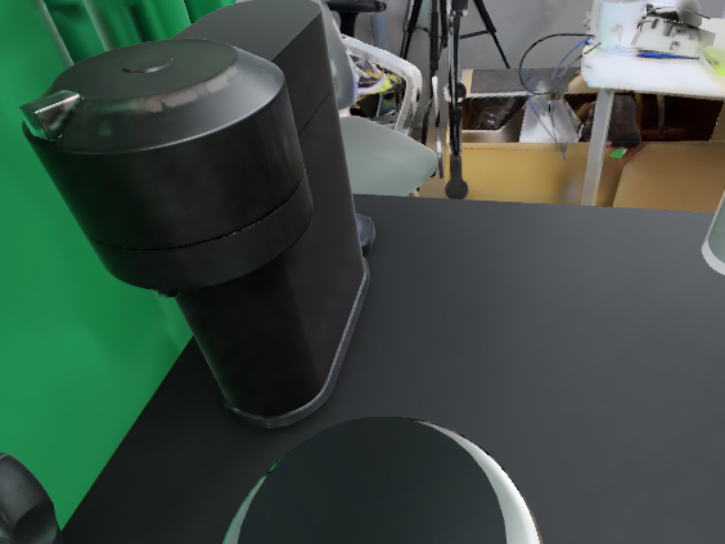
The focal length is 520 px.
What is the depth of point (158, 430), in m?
0.49
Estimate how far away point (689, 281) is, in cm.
60.5
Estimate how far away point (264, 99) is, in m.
0.30
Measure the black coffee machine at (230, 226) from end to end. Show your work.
True size ≈ 31.5 cm
Edges: (161, 40), (303, 420)
Size in pixels = √((303 - 161)² + (420 - 40)²) = 406 px
